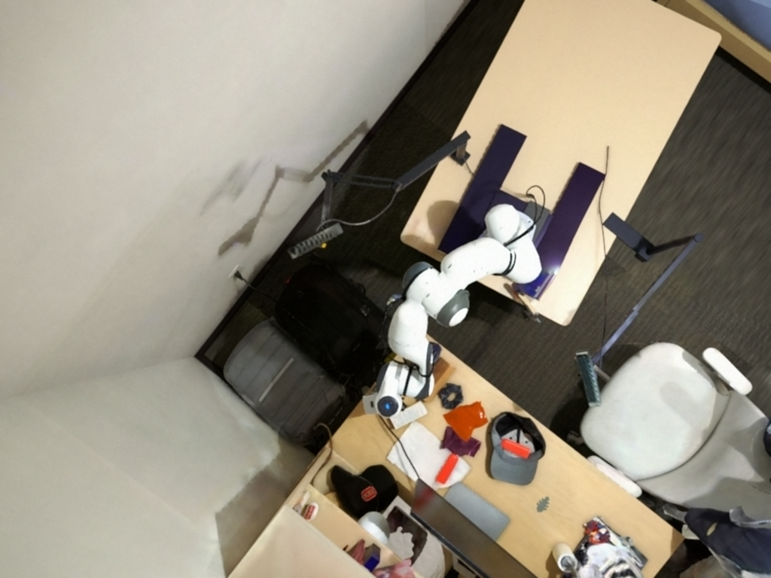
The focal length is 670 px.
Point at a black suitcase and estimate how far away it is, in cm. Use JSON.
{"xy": [337, 302], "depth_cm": 306.6}
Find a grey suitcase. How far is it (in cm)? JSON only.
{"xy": [276, 391], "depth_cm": 307.9}
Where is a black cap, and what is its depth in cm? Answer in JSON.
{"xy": [366, 493], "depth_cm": 243.7}
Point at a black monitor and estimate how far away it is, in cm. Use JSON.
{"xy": [472, 535], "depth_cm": 219.4}
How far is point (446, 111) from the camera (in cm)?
328.8
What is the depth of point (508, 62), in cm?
249.6
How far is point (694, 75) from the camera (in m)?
2.45
